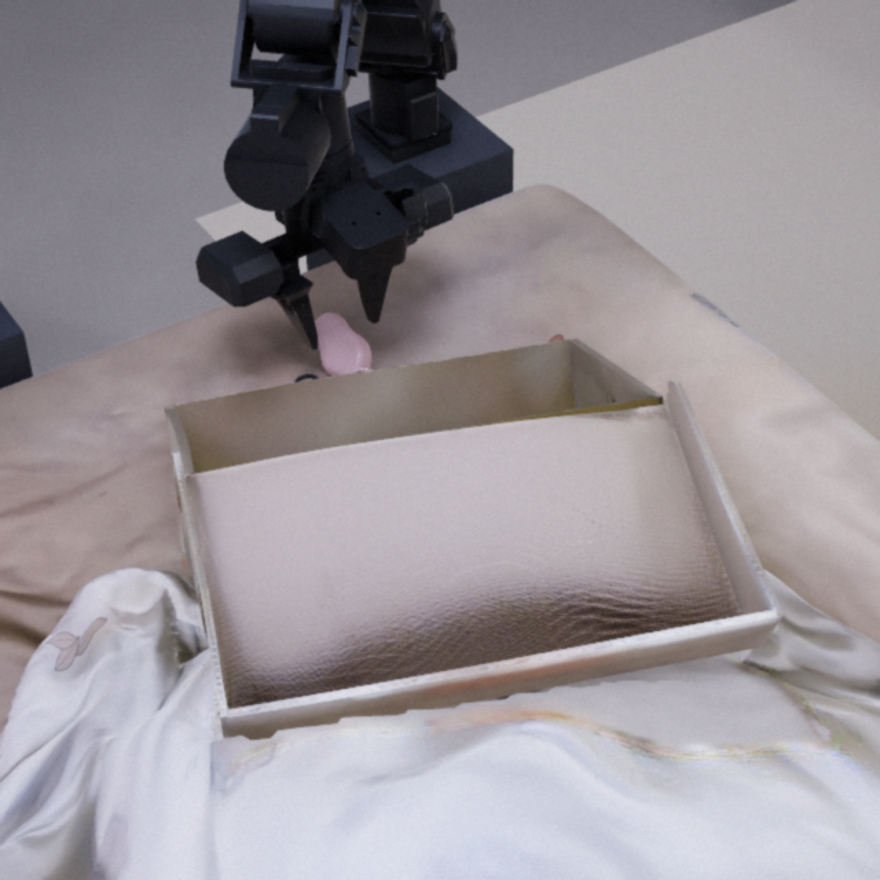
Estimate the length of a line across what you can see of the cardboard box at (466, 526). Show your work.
Actual size ≈ 30.3 cm
Endpoints: (192, 577), (724, 480)
Size in the image = √((724 − 192)² + (577 − 480)²) = 541 px
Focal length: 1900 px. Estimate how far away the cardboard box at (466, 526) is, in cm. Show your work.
Distance = focal length × actual size ÷ size in the image = 1900 × 30.3 ÷ 541 = 106.4 cm
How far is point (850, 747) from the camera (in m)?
0.97
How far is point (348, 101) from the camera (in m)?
2.56
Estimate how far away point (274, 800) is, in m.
0.90
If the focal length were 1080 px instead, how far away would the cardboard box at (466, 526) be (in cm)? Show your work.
Distance = focal length × actual size ÷ size in the image = 1080 × 30.3 ÷ 541 = 60.5 cm
